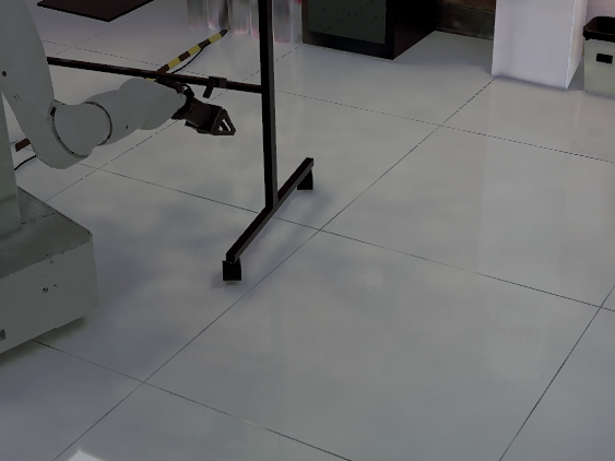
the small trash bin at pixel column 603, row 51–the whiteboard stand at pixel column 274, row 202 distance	4.8 ft
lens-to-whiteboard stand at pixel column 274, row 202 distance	10.1 ft
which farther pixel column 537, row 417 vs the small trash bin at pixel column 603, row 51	the small trash bin at pixel column 603, row 51
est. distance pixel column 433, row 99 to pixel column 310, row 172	2.6 ft
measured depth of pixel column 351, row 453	7.6 ft
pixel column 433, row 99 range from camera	12.9 ft
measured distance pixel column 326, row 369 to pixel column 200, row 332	1.1 ft
